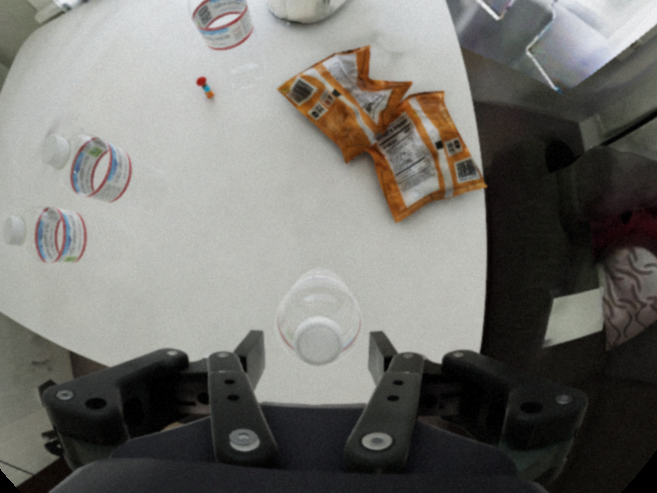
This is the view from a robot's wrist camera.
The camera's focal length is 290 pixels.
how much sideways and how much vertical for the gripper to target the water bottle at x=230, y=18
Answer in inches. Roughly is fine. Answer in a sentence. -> To face the water bottle at x=230, y=18 head-on, the hand should translate 4 inches left and 11 inches up.
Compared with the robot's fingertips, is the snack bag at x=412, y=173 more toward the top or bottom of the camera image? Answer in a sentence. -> The snack bag at x=412, y=173 is nearer the top of the camera image than the robot's fingertips.
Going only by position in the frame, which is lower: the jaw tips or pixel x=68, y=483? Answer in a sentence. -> In the frame, pixel x=68, y=483 appears lower than the jaw tips.
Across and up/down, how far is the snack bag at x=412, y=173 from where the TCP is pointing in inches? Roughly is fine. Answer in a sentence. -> The alignment correction needed for the snack bag at x=412, y=173 in the gripper frame is 4 inches right and 6 inches up.
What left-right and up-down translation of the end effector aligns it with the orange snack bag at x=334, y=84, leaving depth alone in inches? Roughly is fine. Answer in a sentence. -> To point right at the orange snack bag at x=334, y=84, I need to shift 1 inch right and 9 inches up.
